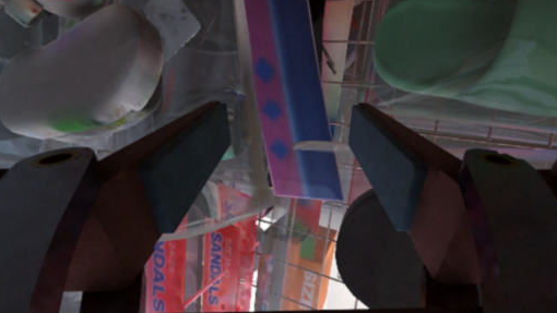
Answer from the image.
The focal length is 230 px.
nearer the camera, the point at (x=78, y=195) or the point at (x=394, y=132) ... The point at (x=78, y=195)
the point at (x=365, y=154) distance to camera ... 0.081 m
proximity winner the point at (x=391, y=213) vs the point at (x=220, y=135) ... The point at (x=391, y=213)
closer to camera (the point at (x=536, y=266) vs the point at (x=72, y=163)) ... The point at (x=536, y=266)
